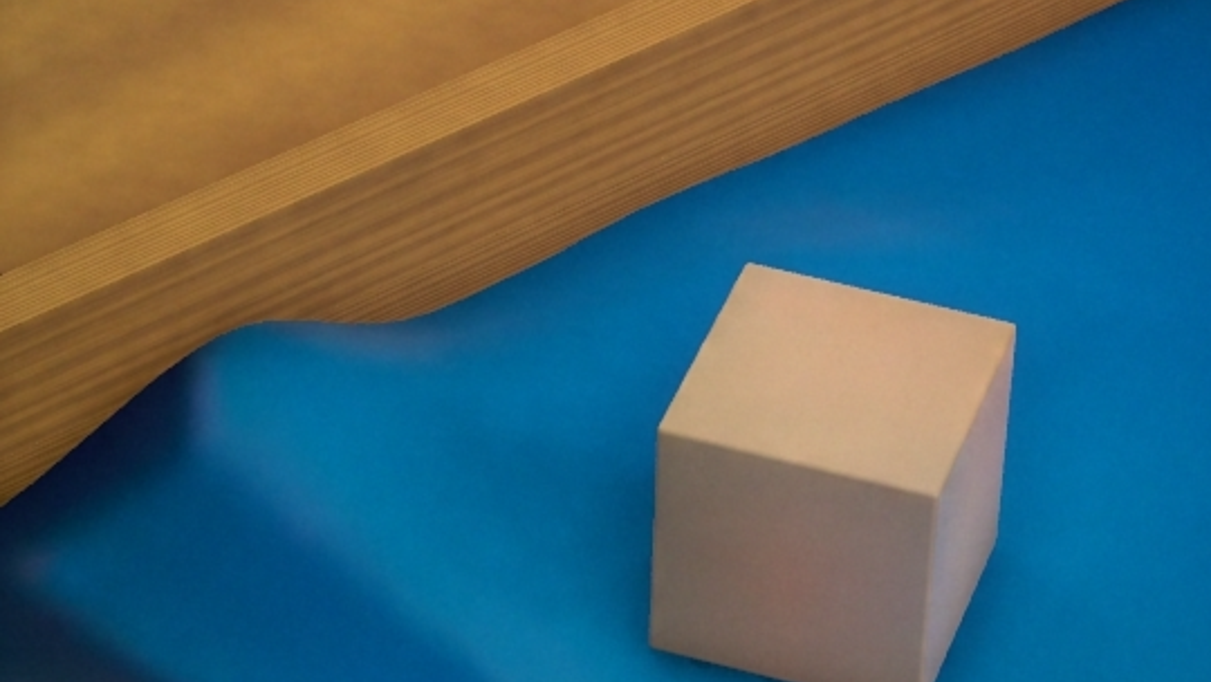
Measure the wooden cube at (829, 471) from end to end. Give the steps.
Real size ~ 4.2 cm
Endpoints: (781, 679), (871, 291)
Size in the image = sqrt((871 - 781)**2 + (679 - 291)**2) = 398 px
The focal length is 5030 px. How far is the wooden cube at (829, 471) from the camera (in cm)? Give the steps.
Depth = focal length * real size / size in the image = 5030 * 4.2 / 398 = 53.1 cm
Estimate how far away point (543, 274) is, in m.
0.576
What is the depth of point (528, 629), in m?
0.527
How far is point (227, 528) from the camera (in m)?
0.534
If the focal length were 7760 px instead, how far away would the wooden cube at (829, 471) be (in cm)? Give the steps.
Depth = focal length * real size / size in the image = 7760 * 4.2 / 398 = 81.9 cm
